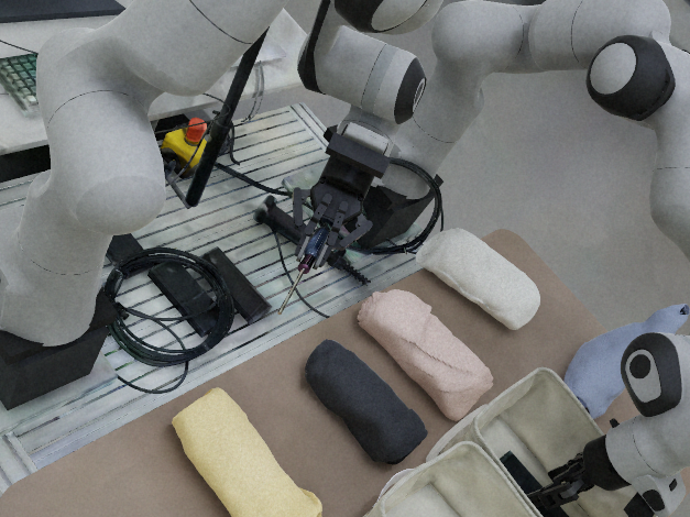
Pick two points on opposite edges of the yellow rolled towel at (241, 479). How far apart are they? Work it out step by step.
True size ≈ 8.9 cm
Edge pixels: (217, 496), (273, 458)
Apparent size = √((273 − 217)² + (496 − 458)²) = 68 px
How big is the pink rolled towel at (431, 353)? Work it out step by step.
True size ≈ 23.9 cm
Edge pixels: (373, 292), (476, 401)
Apparent size = √((476 − 373)² + (401 − 292)²) = 150 px
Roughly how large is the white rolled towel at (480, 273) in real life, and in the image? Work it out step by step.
True size ≈ 23.2 cm
Edge pixels: (431, 238), (535, 313)
Apparent size = √((535 − 431)² + (313 − 238)²) = 128 px
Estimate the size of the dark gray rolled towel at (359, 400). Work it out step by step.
True size ≈ 20.6 cm
Edge pixels: (312, 352), (410, 453)
Apparent size = √((410 − 312)² + (453 − 352)²) = 141 px
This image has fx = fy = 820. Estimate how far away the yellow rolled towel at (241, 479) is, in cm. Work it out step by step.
Depth = focal length × true size / apparent size = 820 × 8.9 / 68 = 107.3 cm
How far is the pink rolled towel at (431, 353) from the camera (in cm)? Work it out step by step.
Depth = focal length × true size / apparent size = 820 × 23.9 / 150 = 130.7 cm
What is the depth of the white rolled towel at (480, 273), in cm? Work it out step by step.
Depth = focal length × true size / apparent size = 820 × 23.2 / 128 = 148.6 cm
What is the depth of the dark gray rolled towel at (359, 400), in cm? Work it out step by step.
Depth = focal length × true size / apparent size = 820 × 20.6 / 141 = 119.8 cm
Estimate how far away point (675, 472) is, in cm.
107.4
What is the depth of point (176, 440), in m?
1.115
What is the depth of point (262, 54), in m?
1.822
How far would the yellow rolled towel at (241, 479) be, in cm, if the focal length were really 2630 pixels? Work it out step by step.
Depth = focal length × true size / apparent size = 2630 × 8.9 / 68 = 344.2 cm
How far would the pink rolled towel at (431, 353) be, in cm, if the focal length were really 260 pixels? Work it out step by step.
Depth = focal length × true size / apparent size = 260 × 23.9 / 150 = 41.4 cm
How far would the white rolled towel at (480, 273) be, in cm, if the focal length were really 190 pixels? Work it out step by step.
Depth = focal length × true size / apparent size = 190 × 23.2 / 128 = 34.4 cm
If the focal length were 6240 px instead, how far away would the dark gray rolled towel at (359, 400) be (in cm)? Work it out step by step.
Depth = focal length × true size / apparent size = 6240 × 20.6 / 141 = 911.7 cm
